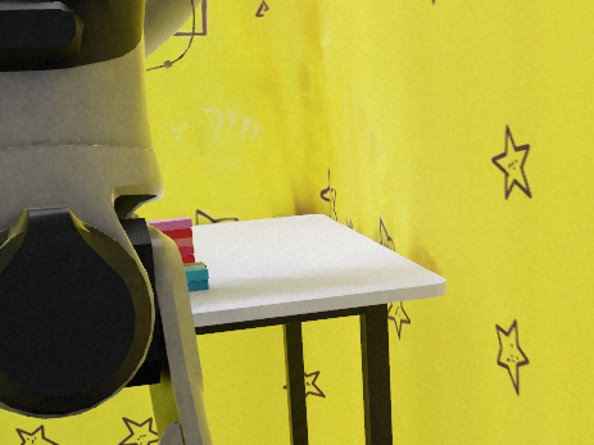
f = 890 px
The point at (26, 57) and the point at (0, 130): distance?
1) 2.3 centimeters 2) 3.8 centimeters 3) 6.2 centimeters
3
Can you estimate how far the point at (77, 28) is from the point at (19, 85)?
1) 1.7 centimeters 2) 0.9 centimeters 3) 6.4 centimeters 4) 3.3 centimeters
3
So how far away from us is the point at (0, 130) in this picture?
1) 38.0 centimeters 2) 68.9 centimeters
2
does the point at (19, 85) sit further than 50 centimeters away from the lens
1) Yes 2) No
1
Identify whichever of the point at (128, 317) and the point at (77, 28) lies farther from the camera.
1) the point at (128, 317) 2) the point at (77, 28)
2
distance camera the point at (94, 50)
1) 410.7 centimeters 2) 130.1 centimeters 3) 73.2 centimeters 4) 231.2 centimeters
3
